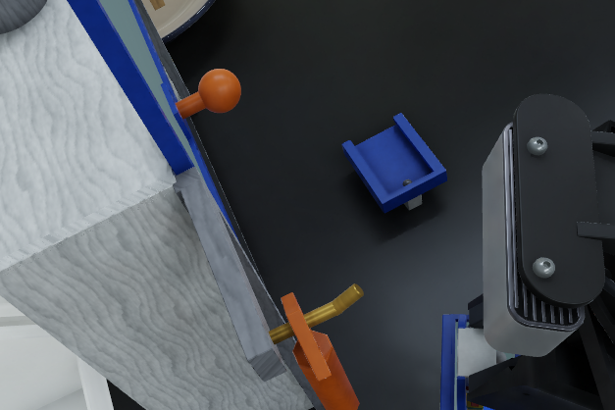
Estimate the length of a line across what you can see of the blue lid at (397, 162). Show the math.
Physical span ≈ 5.5 cm
Opposite edges: (365, 185), (425, 144)
Apparent span = √((425 − 365)² + (185 − 144)²) = 73 px
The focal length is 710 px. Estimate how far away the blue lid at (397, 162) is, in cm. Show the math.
Depth = focal length × physical span / apparent span = 710 × 5.5 / 73 = 53.5 cm
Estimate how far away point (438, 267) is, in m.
0.517
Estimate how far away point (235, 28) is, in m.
0.709
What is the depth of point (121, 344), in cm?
34.4
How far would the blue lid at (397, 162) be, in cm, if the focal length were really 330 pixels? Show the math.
Depth = focal length × physical span / apparent span = 330 × 5.5 / 73 = 24.9 cm
